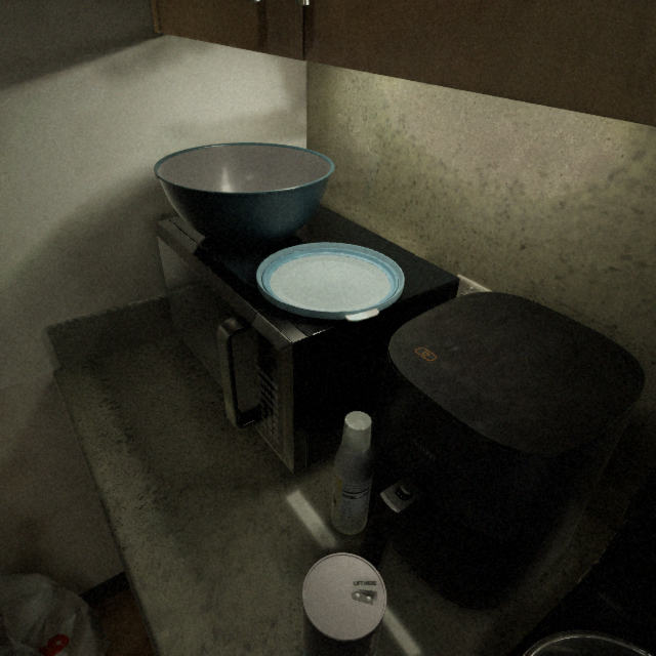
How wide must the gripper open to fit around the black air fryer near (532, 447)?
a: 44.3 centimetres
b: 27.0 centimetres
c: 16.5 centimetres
b
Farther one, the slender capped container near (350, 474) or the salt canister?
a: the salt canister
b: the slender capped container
b
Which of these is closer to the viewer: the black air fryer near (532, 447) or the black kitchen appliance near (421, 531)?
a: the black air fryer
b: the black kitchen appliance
a
